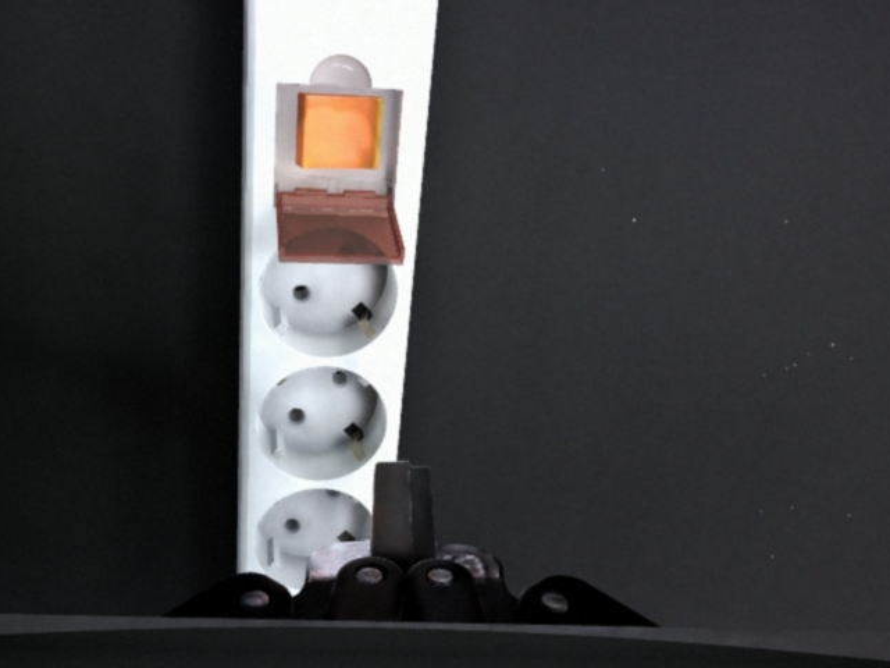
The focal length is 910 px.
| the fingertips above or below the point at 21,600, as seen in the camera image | above |
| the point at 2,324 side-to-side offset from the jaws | 126 millimeters left |
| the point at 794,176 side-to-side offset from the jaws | 134 millimeters right |
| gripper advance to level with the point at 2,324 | 99 millimeters |
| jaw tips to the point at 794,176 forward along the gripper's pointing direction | 137 millimeters |
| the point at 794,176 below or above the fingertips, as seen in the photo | above |
